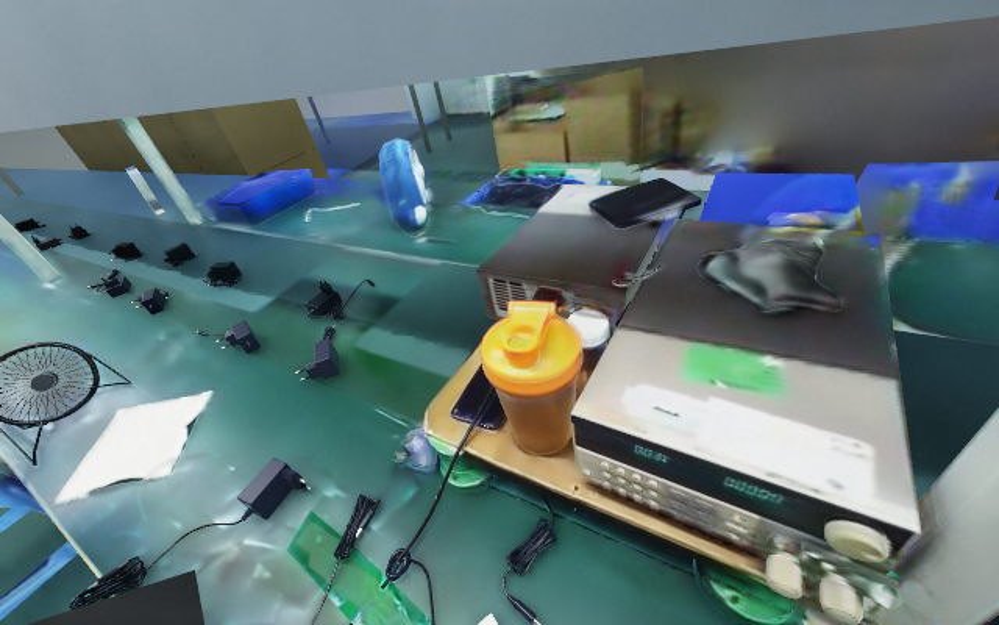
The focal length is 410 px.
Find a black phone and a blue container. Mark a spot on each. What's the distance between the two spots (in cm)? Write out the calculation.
Black phone: pixel (623, 205), depth ~ 64.1 cm
Blue container: pixel (245, 207), depth ~ 135.6 cm
Offset in the image plane ~ 104.6 cm
Depth offset = 135.6 - 64.1 = 71.5 cm
Straight-line distance = sqrt(offset in the image plane**2 + depth offset**2) = sqrt(104.6**2 + 71.5**2) = 126.7 cm
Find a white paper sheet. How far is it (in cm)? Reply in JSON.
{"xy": [119, 452], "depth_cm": 66.8}
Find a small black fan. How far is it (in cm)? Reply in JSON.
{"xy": [58, 378], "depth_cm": 74.8}
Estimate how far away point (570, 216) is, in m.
0.664
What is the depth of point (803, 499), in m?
0.270
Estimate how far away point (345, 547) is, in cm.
47.3
